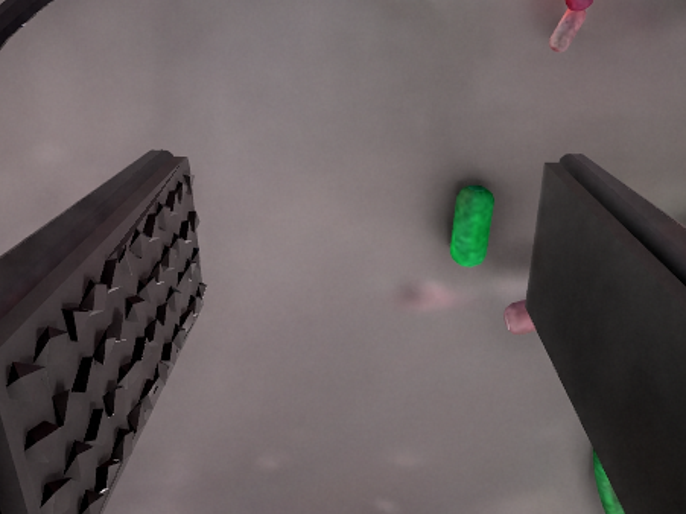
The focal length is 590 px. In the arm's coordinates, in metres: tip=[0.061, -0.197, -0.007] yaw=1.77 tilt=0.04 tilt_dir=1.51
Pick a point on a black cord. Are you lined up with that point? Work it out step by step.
Black cord: at (0, 32)
Going straight down, the gripper lands at: (355, 134)
Error right in the picture ~ -0.053 m
Error up in the picture ~ 0.028 m
Picture right, in the arm's axes = (cos(yaw), sin(yaw)) = (cos(1.77), sin(1.77)) = (-0.198, 0.980)
Picture up, in the arm's axes = (-sin(yaw), cos(yaw)) = (-0.980, -0.198)
Move = error right * picture right + error up * picture up = -0.053 * (-0.198, 0.980) + 0.028 * (-0.980, -0.198) = (-0.017, -0.057) m
New position = tip + move = (0.061, -0.197) + (-0.017, -0.057) = (0.044, -0.254) m
Distance to move = sqrt((-0.017)**2 + (-0.057)**2) = 0.059 m
Lined up (within 0.02 m)? 0.059 >= 0.02, so no
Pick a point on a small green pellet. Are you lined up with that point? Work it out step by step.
Small green pellet: at (466, 227)
Going straight down, the gripper lands at: (355, 134)
Error right in the picture ~ 0.027 m
Error up in the picture ~ -0.022 m
Picture right, in the arm's axes = (cos(yaw), sin(yaw)) = (cos(1.77), sin(1.77)) = (-0.198, 0.980)
Picture up, in the arm's axes = (-sin(yaw), cos(yaw)) = (-0.980, -0.198)
Move = error right * picture right + error up * picture up = 0.027 * (-0.198, 0.980) + (-0.022) * (-0.980, -0.198) = (0.016, 0.031) m
New position = tip + move = (0.061, -0.197) + (0.016, 0.031) = (0.077, -0.166) m
Distance to move = sqrt(0.016**2 + 0.031**2) = 0.035 m
Lined up (within 0.02 m)? 0.035 >= 0.02, so no
